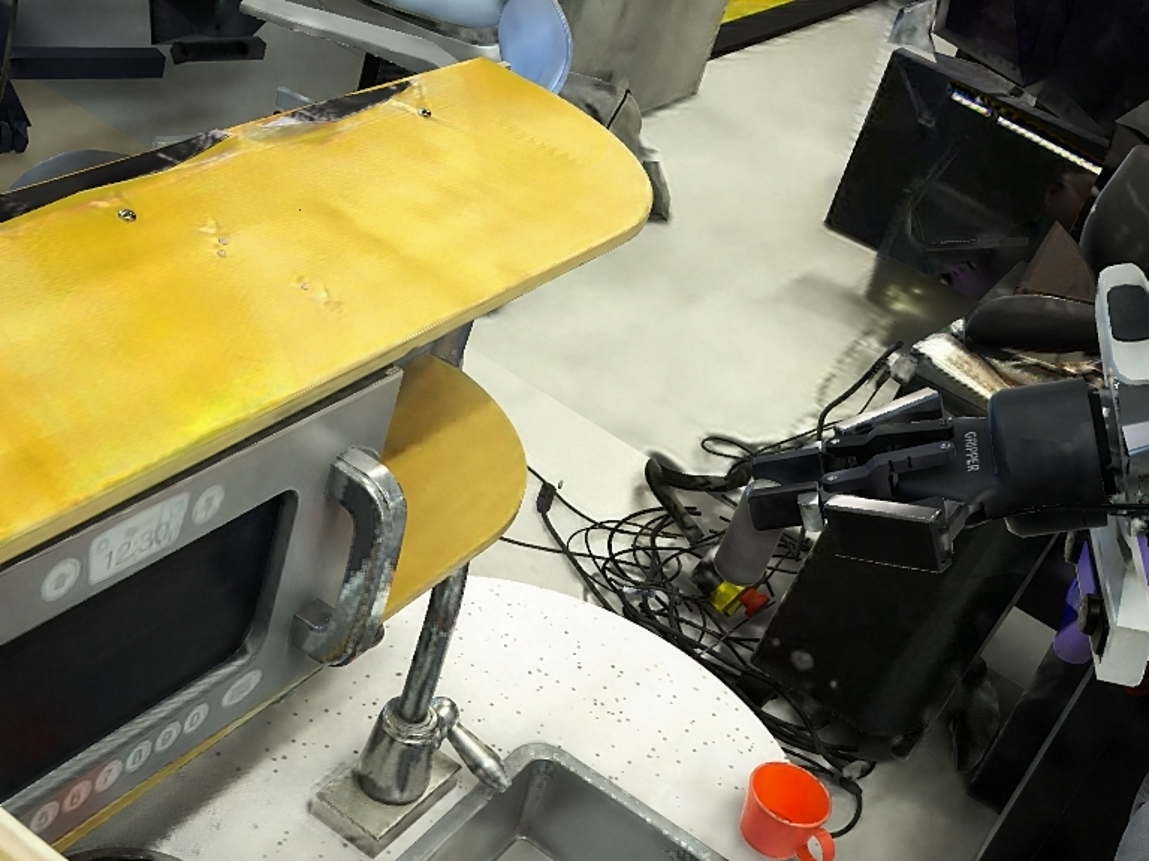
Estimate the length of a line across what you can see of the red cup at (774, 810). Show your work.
Actual span ≈ 5.9 cm
Edge pixels: (742, 810), (831, 810)
Span in pixels = 831 - 742 = 89 px
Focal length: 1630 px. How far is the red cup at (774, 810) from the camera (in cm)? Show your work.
Distance = focal length × actual span / span in pixels = 1630 × 5.9 / 89 = 108.1 cm
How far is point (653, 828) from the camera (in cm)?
108.1
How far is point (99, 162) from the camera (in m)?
1.894
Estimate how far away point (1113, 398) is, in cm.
77.4
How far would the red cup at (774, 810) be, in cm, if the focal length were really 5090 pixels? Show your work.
Distance = focal length × actual span / span in pixels = 5090 × 5.9 / 89 = 337.4 cm
